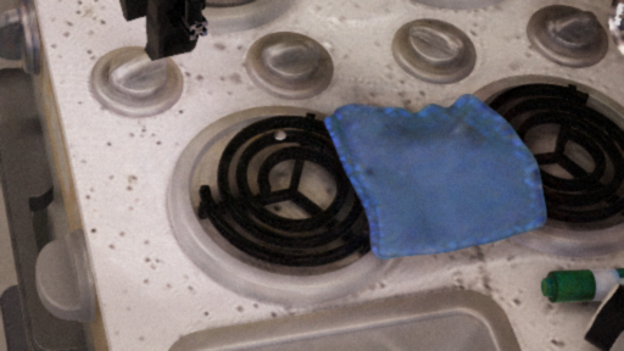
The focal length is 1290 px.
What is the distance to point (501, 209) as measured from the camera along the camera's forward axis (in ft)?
2.352

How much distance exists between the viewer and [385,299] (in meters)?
0.692

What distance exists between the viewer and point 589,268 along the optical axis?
0.726 m

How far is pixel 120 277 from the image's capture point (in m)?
0.675

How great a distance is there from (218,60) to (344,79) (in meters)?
0.078

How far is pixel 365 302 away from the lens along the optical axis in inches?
27.11

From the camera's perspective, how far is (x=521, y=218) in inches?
28.09

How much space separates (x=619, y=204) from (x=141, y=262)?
0.893 ft

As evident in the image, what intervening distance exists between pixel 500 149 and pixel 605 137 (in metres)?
0.072

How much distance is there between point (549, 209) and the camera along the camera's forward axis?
72.4 centimetres

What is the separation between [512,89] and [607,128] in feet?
0.202

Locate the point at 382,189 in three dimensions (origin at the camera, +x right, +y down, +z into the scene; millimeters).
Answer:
(38, 8, 706)

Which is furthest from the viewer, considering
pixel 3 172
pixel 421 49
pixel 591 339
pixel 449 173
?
pixel 3 172

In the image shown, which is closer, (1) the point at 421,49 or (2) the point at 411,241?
(2) the point at 411,241

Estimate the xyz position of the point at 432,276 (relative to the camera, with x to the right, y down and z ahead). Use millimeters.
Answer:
(66, 55, 706)

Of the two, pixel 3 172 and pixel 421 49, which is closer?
pixel 421 49

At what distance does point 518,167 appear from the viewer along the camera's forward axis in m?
0.732
